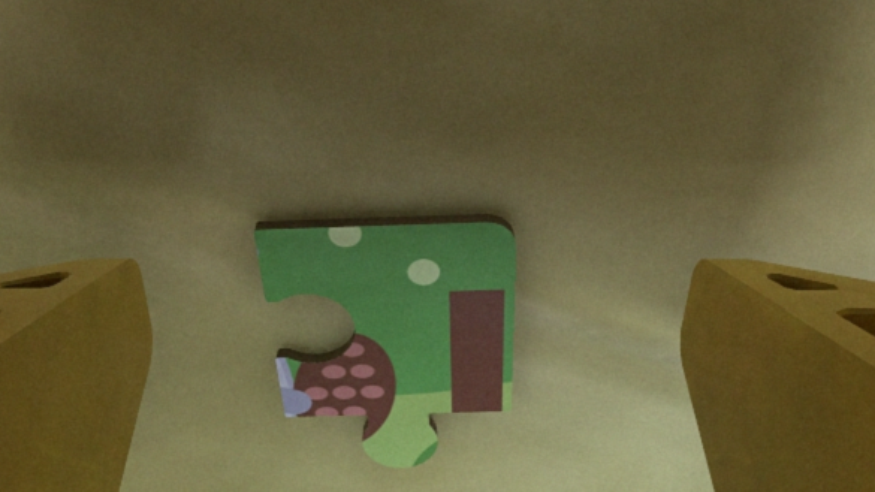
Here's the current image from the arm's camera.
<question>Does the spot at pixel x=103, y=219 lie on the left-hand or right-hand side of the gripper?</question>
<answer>left</answer>
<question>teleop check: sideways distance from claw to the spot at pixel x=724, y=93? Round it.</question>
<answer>right by 5 cm</answer>
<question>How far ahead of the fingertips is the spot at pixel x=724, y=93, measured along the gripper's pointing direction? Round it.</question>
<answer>3 cm</answer>
